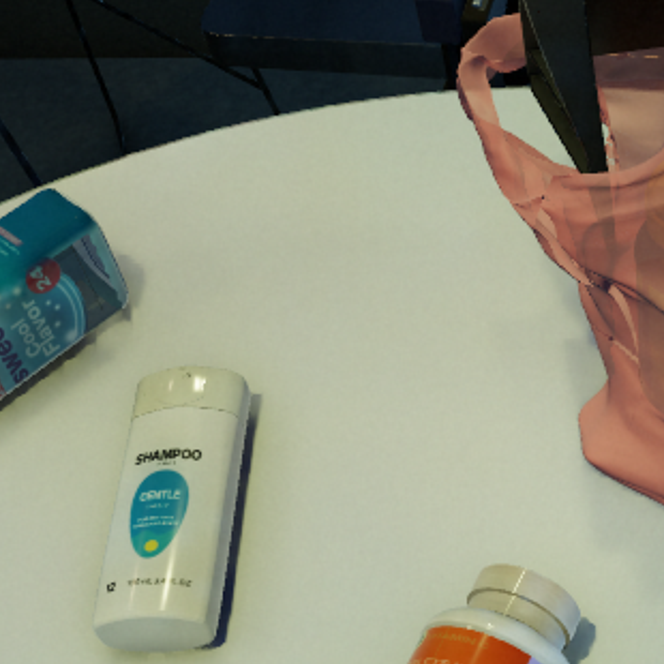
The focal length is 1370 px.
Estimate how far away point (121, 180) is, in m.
0.687
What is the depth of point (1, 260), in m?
0.574
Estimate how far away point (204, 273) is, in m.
0.642
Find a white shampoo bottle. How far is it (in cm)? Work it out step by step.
Pixel: (153, 575)
Edges: (149, 653), (190, 407)
Span in pixels = √((190 − 149)² + (653 − 407)²) = 249 px
True span ≈ 10.1 cm
Depth = focal length × true span ÷ span in pixels = 1370 × 10.1 ÷ 249 = 55.6 cm
